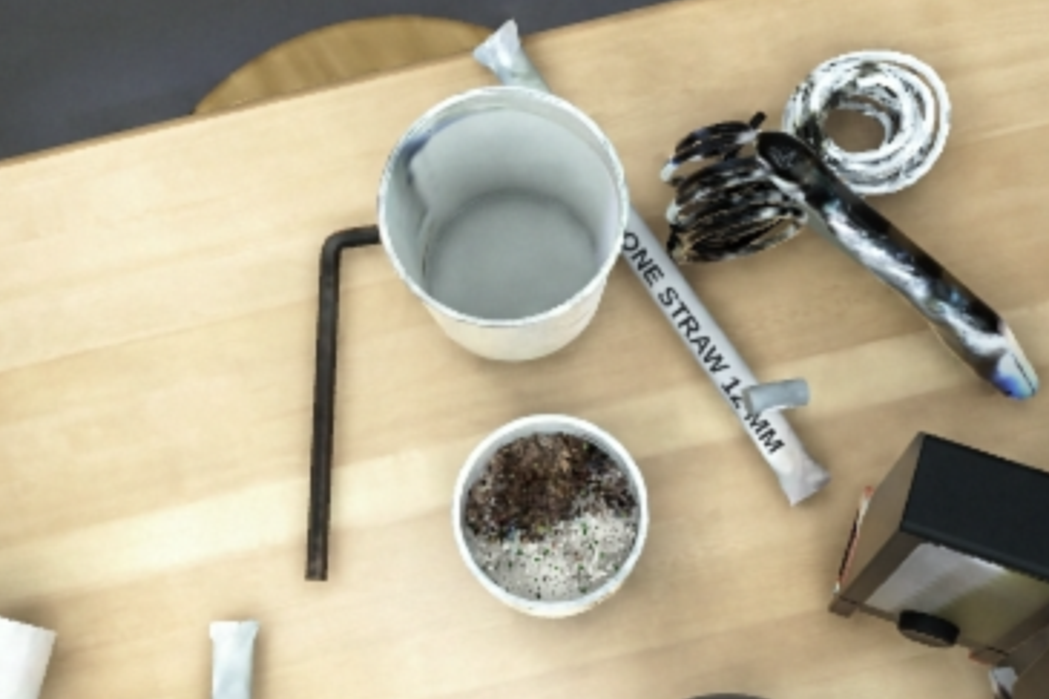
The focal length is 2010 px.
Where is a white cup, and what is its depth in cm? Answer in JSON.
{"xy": [504, 248], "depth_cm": 89.6}
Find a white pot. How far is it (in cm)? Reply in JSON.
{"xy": [553, 524], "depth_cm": 83.0}
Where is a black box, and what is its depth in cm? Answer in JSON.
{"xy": [978, 579], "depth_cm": 71.6}
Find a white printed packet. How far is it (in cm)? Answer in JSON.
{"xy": [771, 444], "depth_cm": 85.7}
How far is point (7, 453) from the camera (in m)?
0.895
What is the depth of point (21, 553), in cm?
88.4
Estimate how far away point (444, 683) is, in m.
0.857
